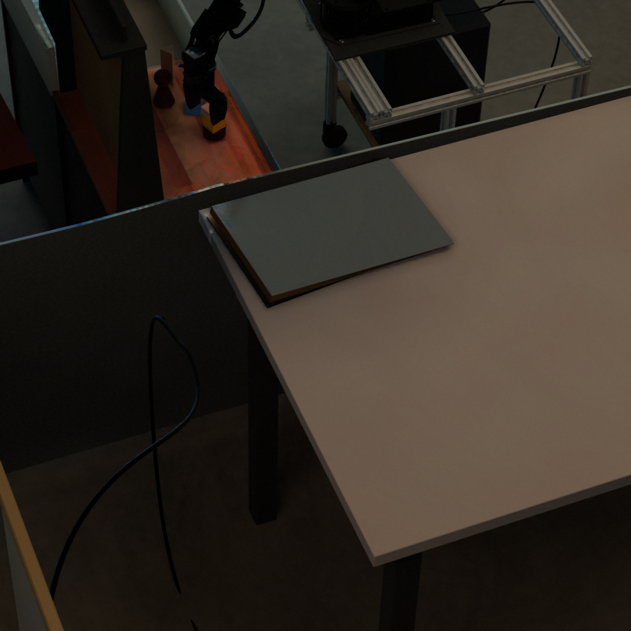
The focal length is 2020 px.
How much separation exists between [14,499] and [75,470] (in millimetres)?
1267

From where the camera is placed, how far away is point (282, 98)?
4361mm

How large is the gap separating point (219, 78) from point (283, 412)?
64.1 centimetres

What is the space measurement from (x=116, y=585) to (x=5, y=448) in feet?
1.069

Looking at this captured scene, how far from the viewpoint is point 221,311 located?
347.5 cm

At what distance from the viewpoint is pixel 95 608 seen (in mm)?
3481

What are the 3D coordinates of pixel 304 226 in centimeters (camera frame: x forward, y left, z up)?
(310.1, 1.7, 13.7)

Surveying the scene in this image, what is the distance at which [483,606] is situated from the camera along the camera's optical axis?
3500mm

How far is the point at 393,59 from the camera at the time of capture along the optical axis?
12.601 ft

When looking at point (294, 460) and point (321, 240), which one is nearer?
point (321, 240)

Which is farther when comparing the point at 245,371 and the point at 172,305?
the point at 245,371

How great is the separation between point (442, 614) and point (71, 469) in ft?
2.396

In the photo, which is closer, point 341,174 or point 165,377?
point 341,174

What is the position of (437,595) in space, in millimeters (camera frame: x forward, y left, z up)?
(3513, -211, -487)

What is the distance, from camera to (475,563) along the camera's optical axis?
140.13 inches

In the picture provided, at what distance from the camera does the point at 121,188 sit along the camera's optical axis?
10.817 feet

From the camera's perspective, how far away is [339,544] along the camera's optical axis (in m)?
3.580
